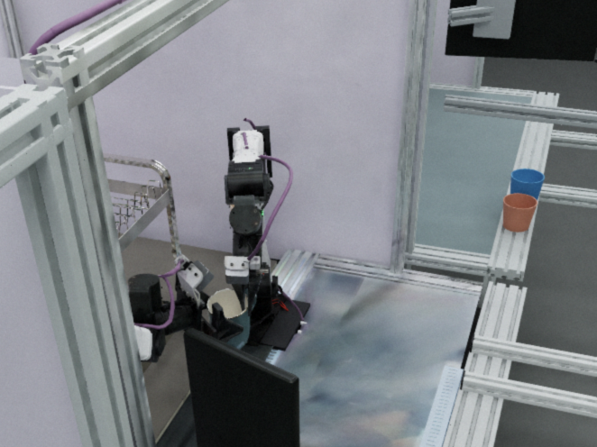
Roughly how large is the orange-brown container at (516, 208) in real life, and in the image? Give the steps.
True size ≈ 10.8 cm
Edges: (520, 193), (520, 232)
Size in the image = 232 - 193 = 39 px
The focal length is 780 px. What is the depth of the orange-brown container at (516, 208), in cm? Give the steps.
Distance from the camera = focal length * true size / size in the image = 780 * 10.8 / 39 = 216.0 cm
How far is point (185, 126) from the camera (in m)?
1.982
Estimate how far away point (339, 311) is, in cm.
184.3
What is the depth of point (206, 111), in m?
1.933
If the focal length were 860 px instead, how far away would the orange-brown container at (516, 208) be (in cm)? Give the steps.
Distance from the camera = focal length * true size / size in the image = 860 * 10.8 / 39 = 238.2 cm
